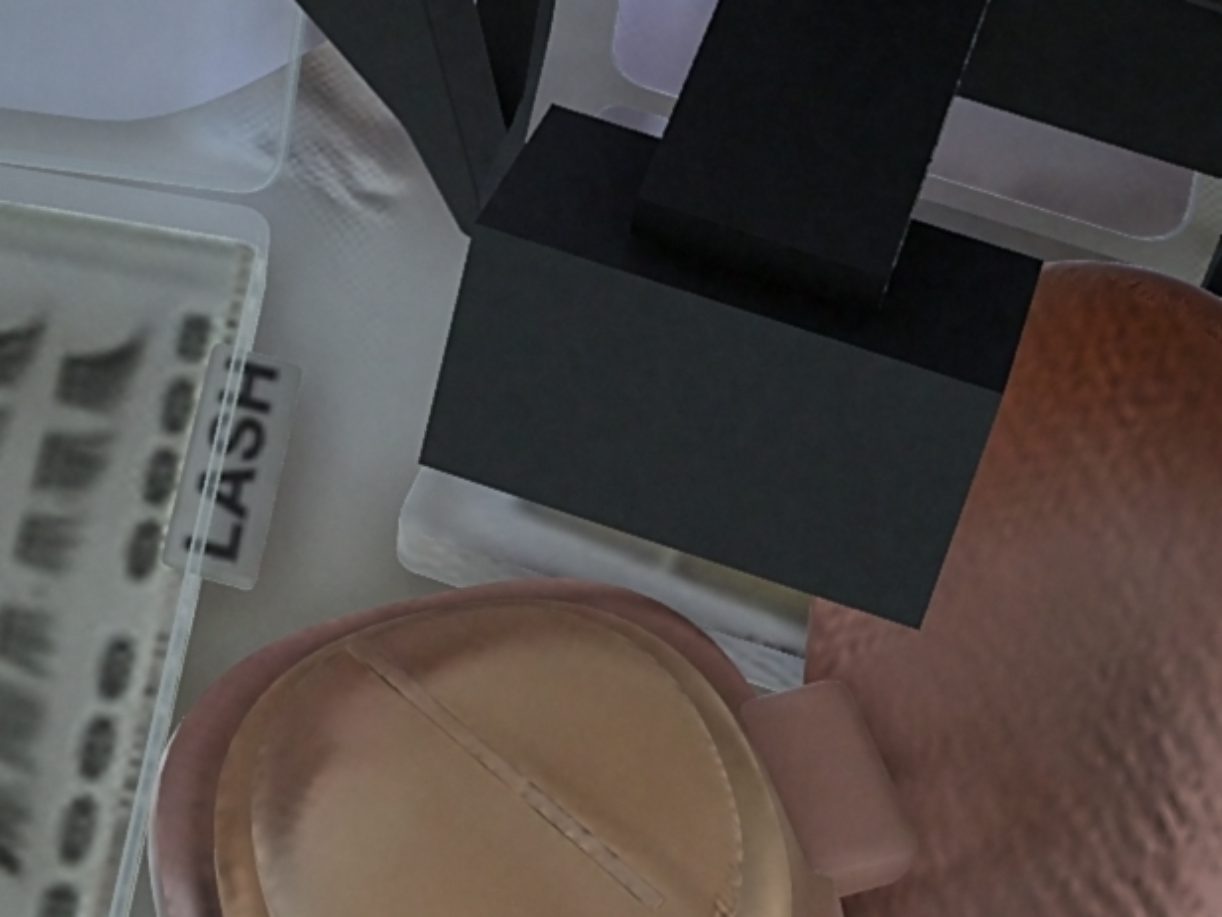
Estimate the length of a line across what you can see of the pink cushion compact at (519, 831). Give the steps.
True size ~ 4.8 cm
Edges: (264, 896), (727, 780)
Size in pixels = sqrt((727 - 264)**2 + (896 - 780)**2) = 477 px
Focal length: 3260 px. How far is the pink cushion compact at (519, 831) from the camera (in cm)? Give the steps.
Depth = focal length * true size / size in pixels = 3260 * 4.8 / 477 = 32.8 cm
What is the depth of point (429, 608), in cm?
35.2
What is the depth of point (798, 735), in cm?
34.7
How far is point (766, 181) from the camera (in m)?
0.249
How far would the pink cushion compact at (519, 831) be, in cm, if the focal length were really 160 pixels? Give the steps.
Depth = focal length * true size / size in pixels = 160 * 4.8 / 477 = 1.6 cm
